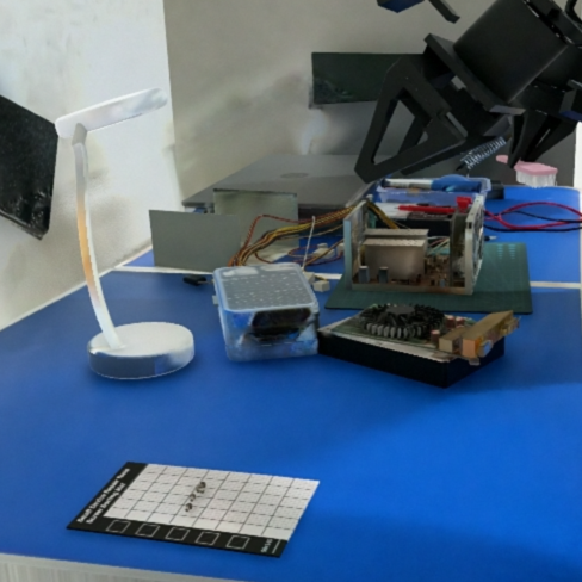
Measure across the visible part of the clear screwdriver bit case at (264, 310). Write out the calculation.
True size ≈ 9.0 cm
Edges: (219, 315), (318, 306)
Size in pixels = √((318 − 219)² + (315 − 306)²) = 99 px
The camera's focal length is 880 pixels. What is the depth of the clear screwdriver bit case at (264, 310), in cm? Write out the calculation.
Distance = focal length × true size / size in pixels = 880 × 9.0 / 99 = 80.0 cm
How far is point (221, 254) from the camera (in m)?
1.09
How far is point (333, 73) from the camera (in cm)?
161.7
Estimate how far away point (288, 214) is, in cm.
120.0
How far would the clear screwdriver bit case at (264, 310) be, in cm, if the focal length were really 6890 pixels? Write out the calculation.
Distance = focal length × true size / size in pixels = 6890 × 9.0 / 99 = 626.4 cm
